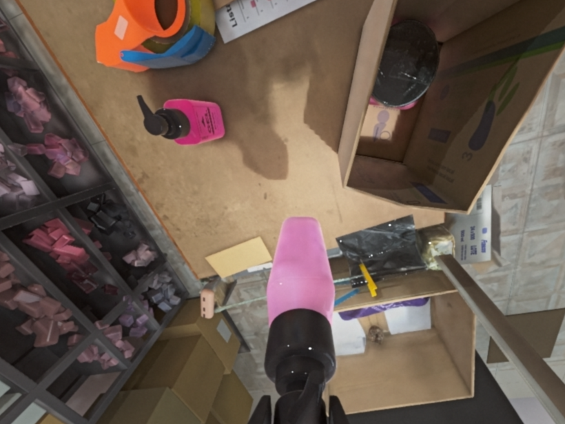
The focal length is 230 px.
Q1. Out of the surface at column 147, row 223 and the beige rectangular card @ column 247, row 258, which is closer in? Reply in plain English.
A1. The beige rectangular card @ column 247, row 258 is nearer the lens.

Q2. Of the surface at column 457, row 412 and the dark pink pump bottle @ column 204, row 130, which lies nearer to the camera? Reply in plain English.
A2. It's the dark pink pump bottle @ column 204, row 130.

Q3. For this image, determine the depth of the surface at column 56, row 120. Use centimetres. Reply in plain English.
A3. Around 149.6 centimeters.

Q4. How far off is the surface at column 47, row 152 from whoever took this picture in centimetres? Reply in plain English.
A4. Approximately 140.8 centimeters.

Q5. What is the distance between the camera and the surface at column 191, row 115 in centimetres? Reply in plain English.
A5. Roughly 32.9 centimeters.

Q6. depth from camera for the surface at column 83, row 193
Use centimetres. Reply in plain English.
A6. Around 140.2 centimeters.

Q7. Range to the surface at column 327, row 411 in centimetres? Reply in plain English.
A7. 62.7 centimeters.

